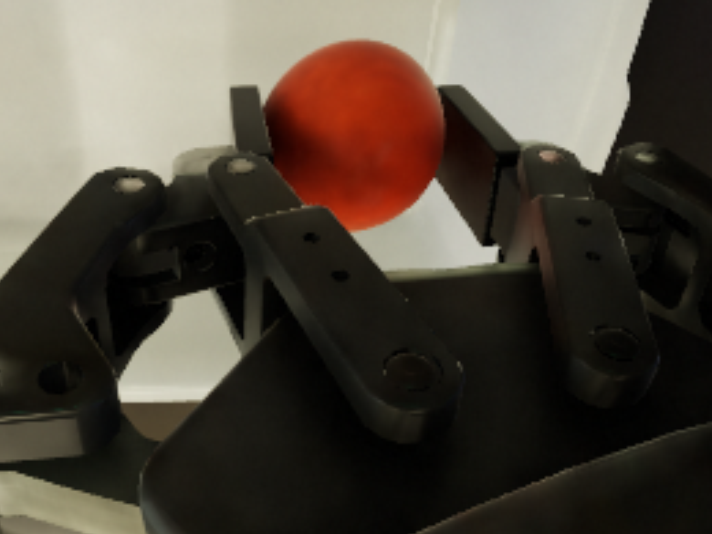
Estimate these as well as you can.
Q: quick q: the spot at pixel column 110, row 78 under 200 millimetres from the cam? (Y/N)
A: N
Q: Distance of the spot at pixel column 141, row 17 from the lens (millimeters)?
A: 283 millimetres
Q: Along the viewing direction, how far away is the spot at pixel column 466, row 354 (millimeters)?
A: 92 millimetres
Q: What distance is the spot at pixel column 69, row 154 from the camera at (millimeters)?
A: 335 millimetres
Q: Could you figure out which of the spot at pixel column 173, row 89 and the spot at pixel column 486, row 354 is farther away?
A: the spot at pixel column 173, row 89
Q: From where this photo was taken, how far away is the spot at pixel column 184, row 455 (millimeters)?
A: 74 millimetres
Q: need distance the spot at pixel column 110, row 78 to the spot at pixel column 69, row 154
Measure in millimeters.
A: 53 millimetres
